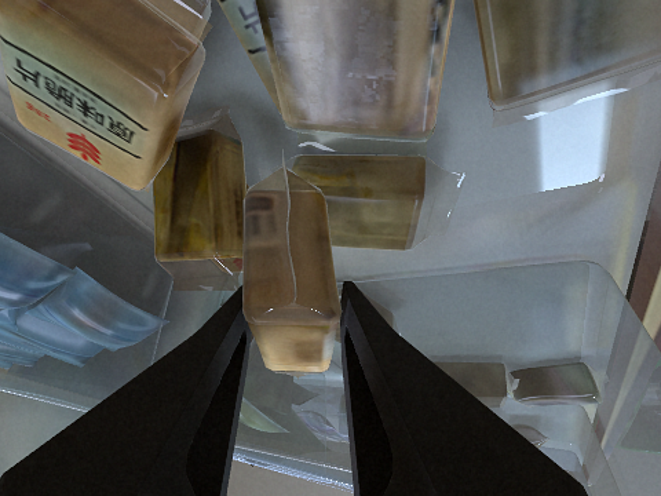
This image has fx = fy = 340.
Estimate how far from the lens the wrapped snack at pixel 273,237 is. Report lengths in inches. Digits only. 3.8
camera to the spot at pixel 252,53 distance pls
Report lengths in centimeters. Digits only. 11.4
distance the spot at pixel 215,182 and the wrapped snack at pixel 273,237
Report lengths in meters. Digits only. 0.079
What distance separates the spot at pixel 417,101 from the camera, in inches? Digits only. 3.5
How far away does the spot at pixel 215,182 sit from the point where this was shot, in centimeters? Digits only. 15.8
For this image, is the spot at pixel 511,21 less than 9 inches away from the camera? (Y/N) Y
